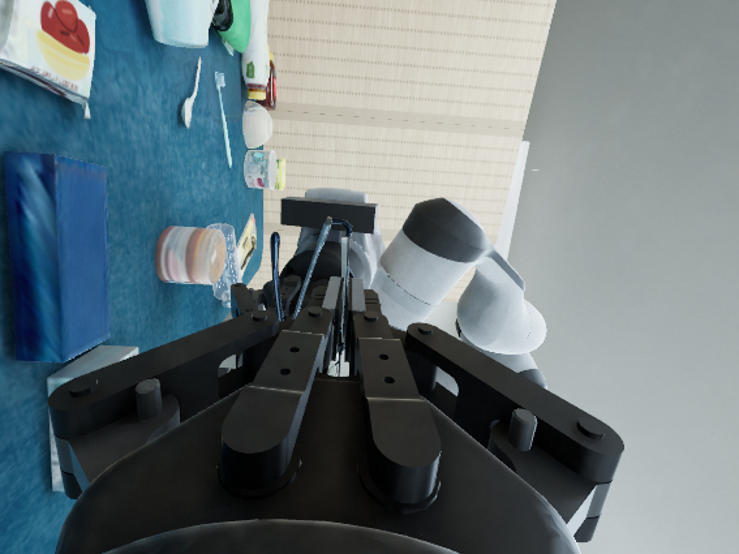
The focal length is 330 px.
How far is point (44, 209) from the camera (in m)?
0.235
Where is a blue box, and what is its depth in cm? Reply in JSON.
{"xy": [34, 250], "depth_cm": 23.8}
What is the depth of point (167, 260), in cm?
43.7
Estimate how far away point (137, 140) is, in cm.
38.5
